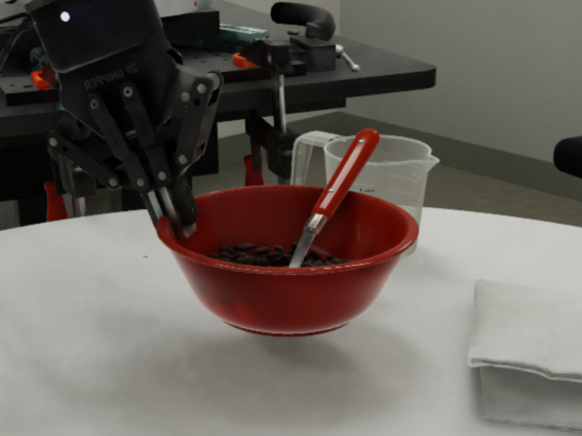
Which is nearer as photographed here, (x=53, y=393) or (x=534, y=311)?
(x=53, y=393)

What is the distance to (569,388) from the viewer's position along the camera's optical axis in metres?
0.649

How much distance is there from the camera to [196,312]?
2.482 ft

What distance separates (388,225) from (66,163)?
37.6cm

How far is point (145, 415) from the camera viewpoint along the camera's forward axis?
619mm

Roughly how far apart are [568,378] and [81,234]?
44.9 centimetres

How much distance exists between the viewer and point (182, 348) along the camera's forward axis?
702mm

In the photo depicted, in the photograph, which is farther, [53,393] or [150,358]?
[150,358]

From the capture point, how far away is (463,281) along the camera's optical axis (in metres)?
0.815

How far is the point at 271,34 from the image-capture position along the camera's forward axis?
1364 mm

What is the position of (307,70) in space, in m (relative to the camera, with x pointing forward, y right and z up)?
(1.115, 0.017, 0.152)

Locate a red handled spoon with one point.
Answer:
[370,140]

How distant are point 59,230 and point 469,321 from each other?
1.204ft

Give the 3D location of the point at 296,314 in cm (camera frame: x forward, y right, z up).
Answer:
(62.7, 0.3, -5.6)

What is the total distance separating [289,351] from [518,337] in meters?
0.143

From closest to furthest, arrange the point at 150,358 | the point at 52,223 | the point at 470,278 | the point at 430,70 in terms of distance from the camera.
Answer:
the point at 150,358 < the point at 470,278 < the point at 52,223 < the point at 430,70

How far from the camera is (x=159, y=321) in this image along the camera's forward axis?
74.1 centimetres

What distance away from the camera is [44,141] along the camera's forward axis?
1.057 meters
